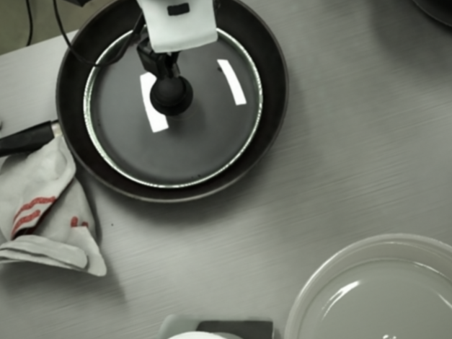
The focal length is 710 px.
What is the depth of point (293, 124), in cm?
97.6
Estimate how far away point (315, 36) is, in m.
1.00
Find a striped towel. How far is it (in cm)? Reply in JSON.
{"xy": [32, 226], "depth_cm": 91.3}
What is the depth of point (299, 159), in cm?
96.4
